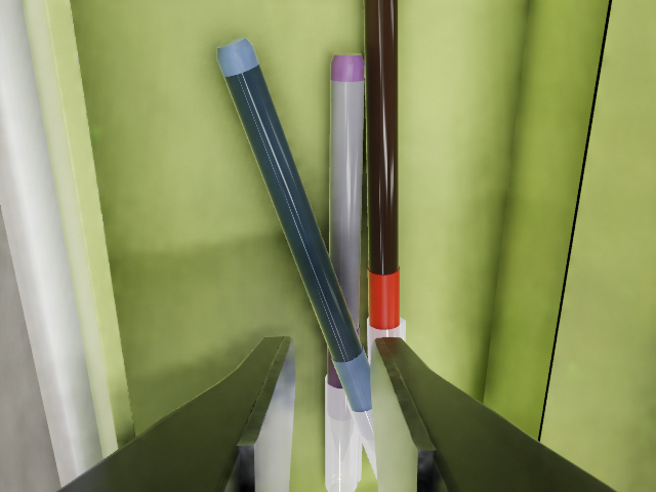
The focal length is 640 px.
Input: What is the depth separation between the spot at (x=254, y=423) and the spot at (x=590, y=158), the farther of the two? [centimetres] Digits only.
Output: 4.6
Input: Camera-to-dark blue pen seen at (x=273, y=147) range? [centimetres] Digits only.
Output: 14.4
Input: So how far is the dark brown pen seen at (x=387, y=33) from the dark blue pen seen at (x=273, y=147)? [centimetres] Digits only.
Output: 4.1
